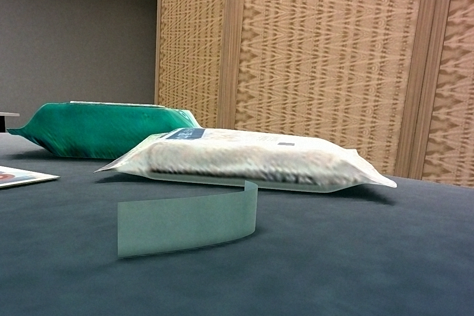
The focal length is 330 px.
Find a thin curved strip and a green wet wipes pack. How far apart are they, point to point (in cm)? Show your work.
Thin curved strip: at (169, 222), depth ≈ 11.4 cm
Green wet wipes pack: at (81, 134), depth ≈ 32.3 cm
Offset in the image plane ≈ 12.5 cm
Depth offset = 32.3 - 11.4 = 20.9 cm
Straight-line distance = √(offset in the image plane² + depth offset²) = √(12.5² + 20.9²) = 24.4 cm
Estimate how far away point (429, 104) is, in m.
0.812
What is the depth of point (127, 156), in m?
0.261
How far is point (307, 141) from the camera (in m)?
0.260
